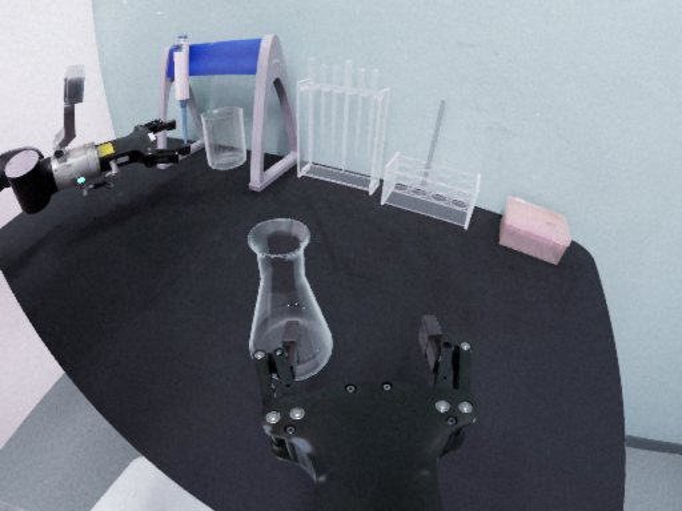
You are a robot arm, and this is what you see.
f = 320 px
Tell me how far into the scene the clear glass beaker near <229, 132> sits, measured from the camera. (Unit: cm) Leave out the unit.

58.3

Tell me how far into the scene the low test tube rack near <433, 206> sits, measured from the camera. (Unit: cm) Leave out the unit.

54.3

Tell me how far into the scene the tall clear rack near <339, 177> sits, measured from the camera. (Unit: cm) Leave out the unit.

59.6

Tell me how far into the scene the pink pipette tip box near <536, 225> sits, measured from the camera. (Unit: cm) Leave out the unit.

43.5

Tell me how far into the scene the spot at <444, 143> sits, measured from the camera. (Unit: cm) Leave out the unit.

53.0

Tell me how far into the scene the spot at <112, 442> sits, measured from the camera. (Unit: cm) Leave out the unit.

77.0

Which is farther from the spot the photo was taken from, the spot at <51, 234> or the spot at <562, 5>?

spot at <51, 234>

